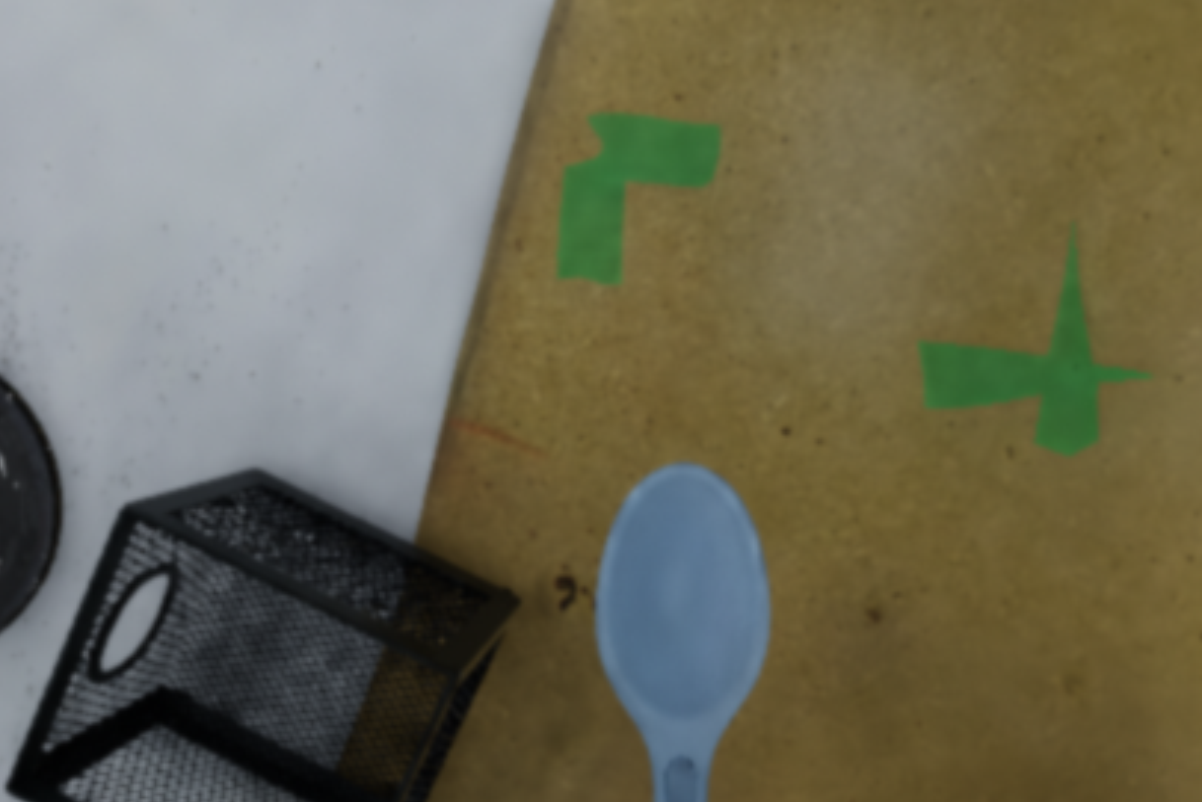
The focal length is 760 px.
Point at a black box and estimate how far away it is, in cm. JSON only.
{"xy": [34, 788], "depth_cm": 23.1}
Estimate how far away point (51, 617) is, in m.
0.293
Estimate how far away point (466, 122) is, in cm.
26.2
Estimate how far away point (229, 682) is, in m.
0.283
